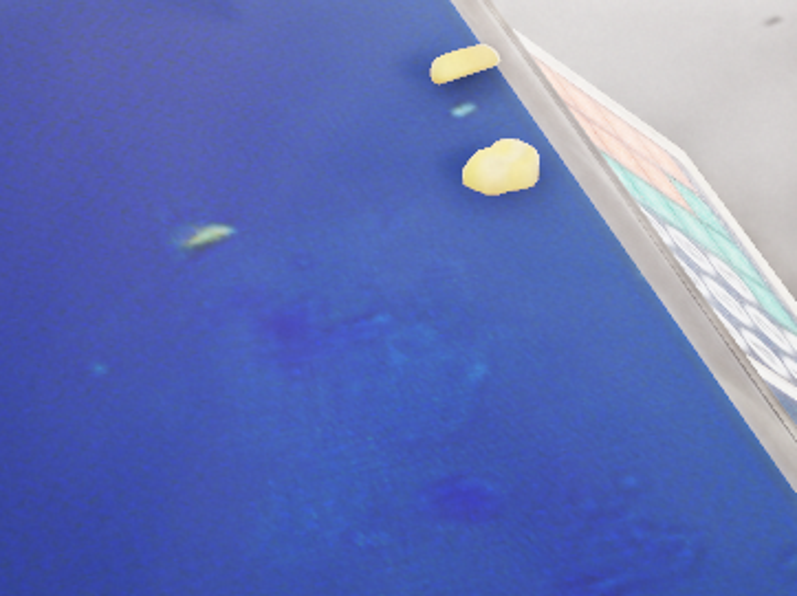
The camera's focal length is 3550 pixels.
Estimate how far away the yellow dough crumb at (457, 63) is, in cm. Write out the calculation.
Actual size ≈ 1.4 cm
Opposite edges: (431, 72), (495, 51)
Size in the image = sqrt((495 - 431)^2 + (72 - 51)^2) = 67 px
Depth = focal length * actual size / size in the image = 3550 * 1.4 / 67 = 74.2 cm
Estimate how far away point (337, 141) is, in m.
0.677
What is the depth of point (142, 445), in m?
0.608
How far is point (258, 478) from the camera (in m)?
0.604
